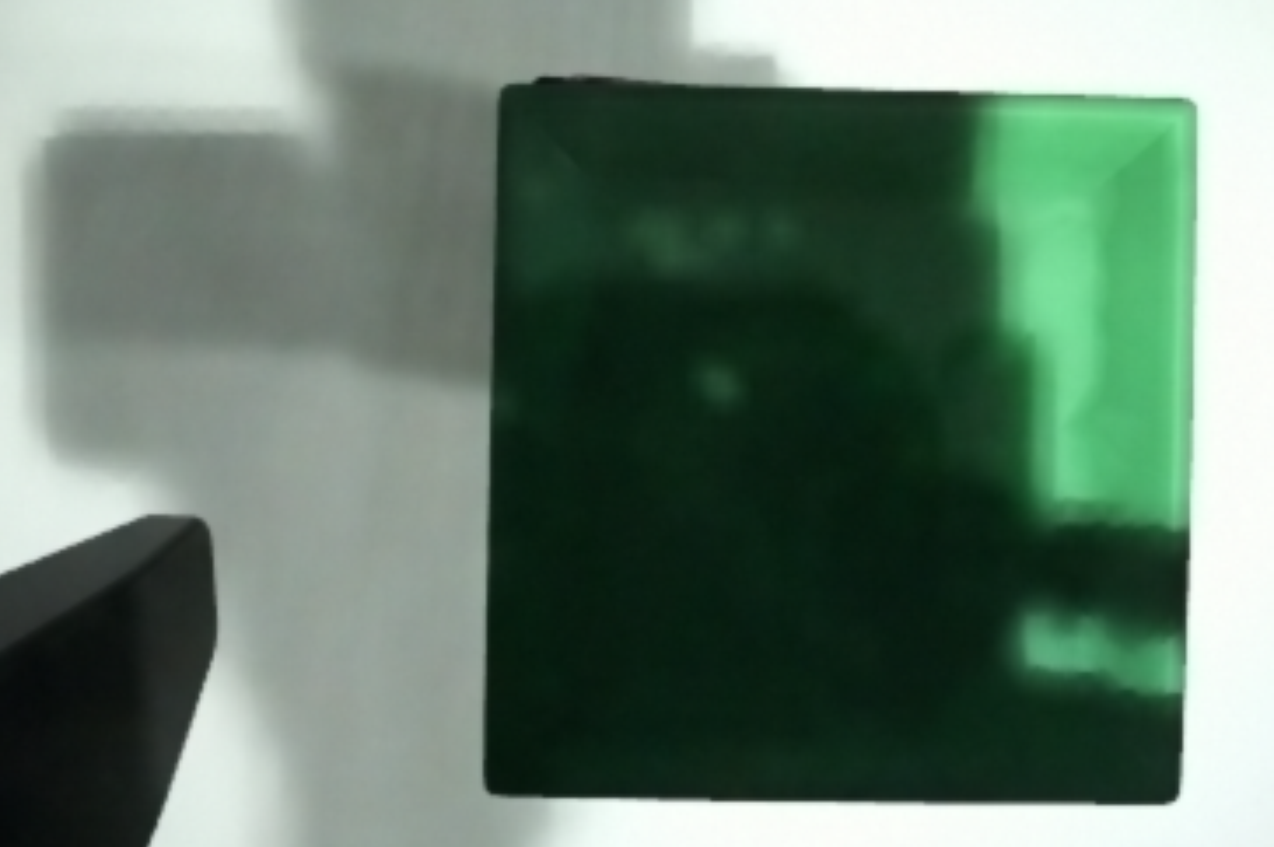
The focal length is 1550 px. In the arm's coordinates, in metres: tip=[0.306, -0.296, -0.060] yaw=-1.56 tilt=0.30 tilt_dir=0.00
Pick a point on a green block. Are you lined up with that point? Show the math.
Green block: at (831, 383)
Spot straight below the gripper: (816, 584)
Offset right in the image ≈ 0.000 m
Offset up in the image ≈ 0.016 m
Image right, in the arm's axes = (cos(yaw), sin(yaw)) = (cos(-1.56), sin(-1.56)) = (0.011, -1.000)
Image up, in the arm's axes = (-sin(yaw), cos(yaw)) = (1.000, 0.011)
Move = offset right × image right + offset up × image up = 0.000 × (0.011, -1.000) + 0.016 × (1.000, 0.011) = (0.016, 0.000) m
New position = tip + move = (0.306, -0.296) + (0.016, 0.000) = (0.322, -0.296) m
Distance to move = √(0.016² + 0.000²) = 0.016 m
Lined up (within 0.02 m)? 0.016 < 0.02, so yes
